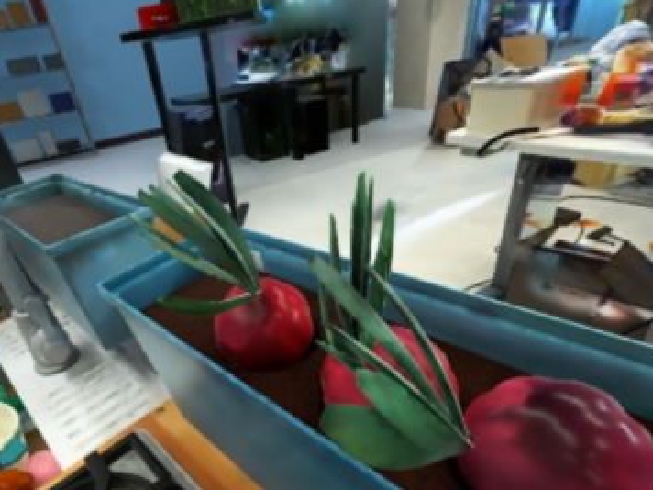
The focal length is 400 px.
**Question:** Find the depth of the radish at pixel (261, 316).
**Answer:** 17.6 cm.

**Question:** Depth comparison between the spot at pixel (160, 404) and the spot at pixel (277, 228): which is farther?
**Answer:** The spot at pixel (277, 228).

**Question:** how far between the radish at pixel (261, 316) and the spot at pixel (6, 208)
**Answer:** 44.9 cm.

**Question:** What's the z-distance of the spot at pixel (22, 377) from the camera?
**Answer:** 37.0 cm.

